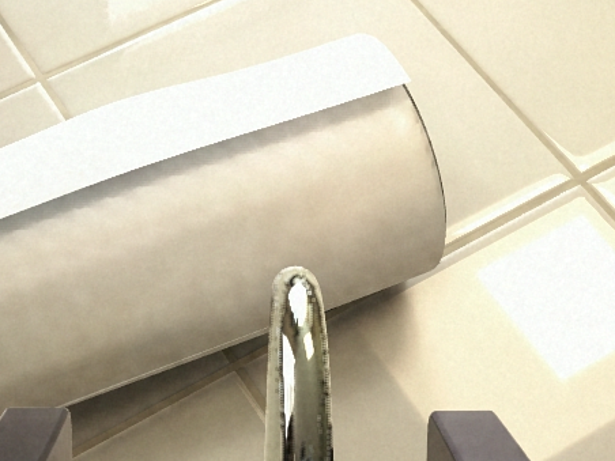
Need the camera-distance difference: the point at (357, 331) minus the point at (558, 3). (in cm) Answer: Approximately -9.3 centimeters.
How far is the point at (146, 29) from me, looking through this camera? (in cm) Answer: Estimated at 52.3 centimeters.
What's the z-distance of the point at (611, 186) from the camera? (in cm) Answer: Close to 48.5 centimeters.
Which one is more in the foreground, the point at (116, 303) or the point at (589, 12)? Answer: The point at (116, 303) sits closer.
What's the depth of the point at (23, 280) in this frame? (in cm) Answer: 36.4 centimeters from the camera.
